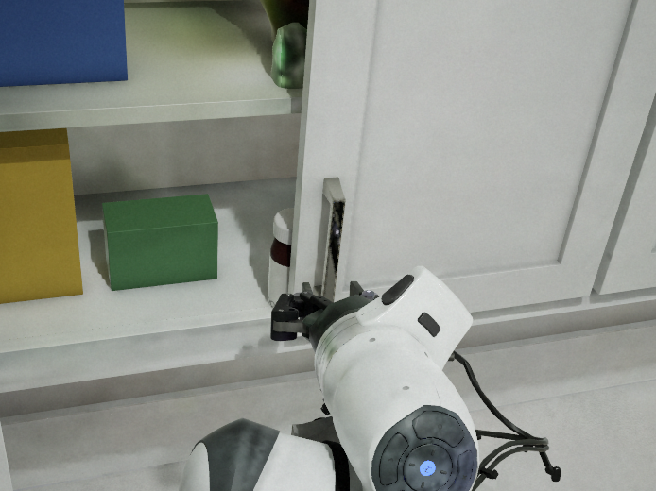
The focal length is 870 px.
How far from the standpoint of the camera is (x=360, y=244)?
920 mm

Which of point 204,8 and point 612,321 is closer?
point 204,8

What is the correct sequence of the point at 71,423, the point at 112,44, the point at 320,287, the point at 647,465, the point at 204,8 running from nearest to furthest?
the point at 112,44 → the point at 320,287 → the point at 204,8 → the point at 71,423 → the point at 647,465

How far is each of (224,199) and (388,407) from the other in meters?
0.643

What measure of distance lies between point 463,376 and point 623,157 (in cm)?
70.1

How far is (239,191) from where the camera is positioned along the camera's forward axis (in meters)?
1.167

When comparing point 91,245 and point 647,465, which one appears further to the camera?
point 647,465

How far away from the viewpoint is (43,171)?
864 mm

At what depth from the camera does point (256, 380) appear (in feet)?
4.699

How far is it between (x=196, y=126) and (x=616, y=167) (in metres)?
0.518

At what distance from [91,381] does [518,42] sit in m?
0.843

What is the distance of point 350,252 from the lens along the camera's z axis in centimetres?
92.3

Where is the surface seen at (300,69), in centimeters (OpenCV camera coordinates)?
(-2.7, -17.2, 84.7)

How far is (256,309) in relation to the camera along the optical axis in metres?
0.970

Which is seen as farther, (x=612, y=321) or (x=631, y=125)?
(x=612, y=321)

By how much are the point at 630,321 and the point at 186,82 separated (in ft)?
3.614

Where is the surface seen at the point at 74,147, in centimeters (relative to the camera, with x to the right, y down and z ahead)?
(-31.7, -12.2, 108.7)

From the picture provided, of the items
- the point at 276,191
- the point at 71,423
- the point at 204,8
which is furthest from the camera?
the point at 71,423

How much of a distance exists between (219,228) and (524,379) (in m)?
0.772

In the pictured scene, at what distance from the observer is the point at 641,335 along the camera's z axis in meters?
1.645

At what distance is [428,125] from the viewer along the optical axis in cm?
85.7

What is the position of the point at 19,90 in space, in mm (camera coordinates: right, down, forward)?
(-284, -143, 801)

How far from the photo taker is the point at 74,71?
81.4cm
